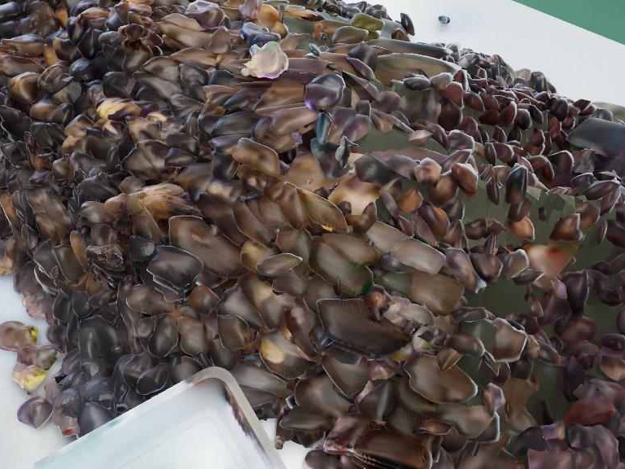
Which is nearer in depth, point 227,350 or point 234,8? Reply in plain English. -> In the depth comparison of point 227,350 and point 234,8, the closer one is point 227,350.
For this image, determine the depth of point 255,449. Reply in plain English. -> The camera sees point 255,449 at a depth of 51.2 cm.
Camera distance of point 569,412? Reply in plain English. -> The distance between the lens and point 569,412 is 65.1 cm.
